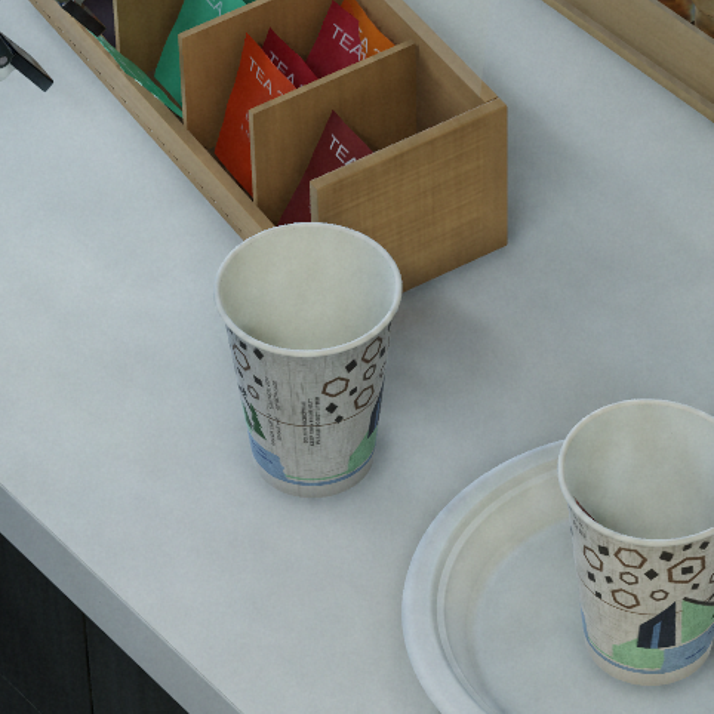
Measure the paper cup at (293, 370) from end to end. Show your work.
Real span ≈ 13.3 cm
Opposite edges: (274, 488), (319, 222)
Span in the image = √((319 - 274)² + (488 - 222)²) = 270 px
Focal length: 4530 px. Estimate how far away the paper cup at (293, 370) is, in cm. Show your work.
Depth = focal length · real span / span in the image = 4530 · 13.3 / 270 = 223.1 cm
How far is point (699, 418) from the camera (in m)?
2.053
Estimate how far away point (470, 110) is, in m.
2.234
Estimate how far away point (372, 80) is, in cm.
228.4
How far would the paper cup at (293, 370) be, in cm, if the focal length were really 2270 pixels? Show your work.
Depth = focal length · real span / span in the image = 2270 · 13.3 / 270 = 111.8 cm
